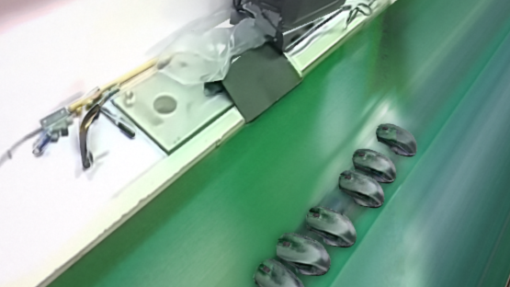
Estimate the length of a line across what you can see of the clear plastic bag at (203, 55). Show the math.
True size ≈ 35.6 cm
Edge pixels: (155, 67), (272, 39)
Apparent size = √((272 - 155)² + (67 - 39)²) = 120 px
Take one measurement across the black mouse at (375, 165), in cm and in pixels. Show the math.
True size ≈ 11.6 cm
Edge pixels: (354, 153), (395, 177)
Apparent size = √((395 - 354)² + (177 - 153)²) = 48 px
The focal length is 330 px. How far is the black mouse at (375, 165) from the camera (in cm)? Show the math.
Depth = focal length · true size / apparent size = 330 · 11.6 / 48 = 79.8 cm
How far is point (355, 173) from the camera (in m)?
0.781
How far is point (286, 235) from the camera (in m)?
0.685
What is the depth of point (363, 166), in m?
0.798
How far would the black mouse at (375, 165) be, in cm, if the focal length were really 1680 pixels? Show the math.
Depth = focal length · true size / apparent size = 1680 · 11.6 / 48 = 406.0 cm
